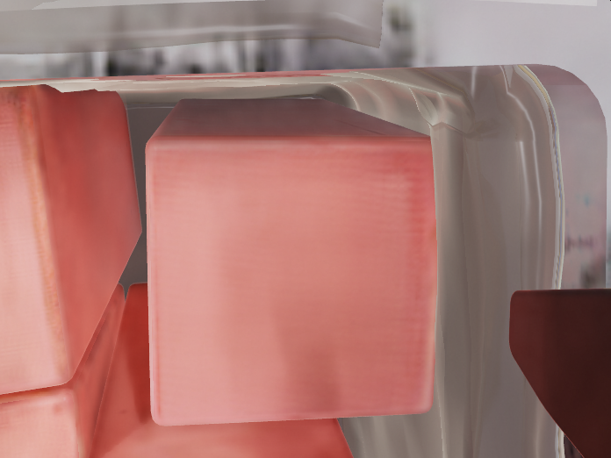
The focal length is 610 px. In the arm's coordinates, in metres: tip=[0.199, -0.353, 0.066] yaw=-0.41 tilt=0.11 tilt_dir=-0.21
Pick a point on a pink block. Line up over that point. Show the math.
Pink block: pixel (299, 292)
Going straight down, the gripper lands at: (235, 223)
Offset right in the picture: about 0.019 m
Offset up in the picture: about -0.022 m
Picture right, in the arm's axes = (cos(yaw), sin(yaw)) = (cos(-0.41), sin(-0.41)) = (0.917, -0.399)
Picture up, in the arm's axes = (-sin(yaw), cos(yaw)) = (0.399, 0.917)
Move = offset right * picture right + offset up * picture up = 0.019 * (0.917, -0.399) + (-0.022) * (0.399, 0.917) = (0.009, -0.028) m
Target = tip + move = (0.199, -0.353) + (0.009, -0.028) = (0.208, -0.381) m
Distance to move = sqrt(0.009^2 + (-0.028)^2) = 0.029 m
Already lined up (within 0.02 m)? 0.029 >= 0.02, so no
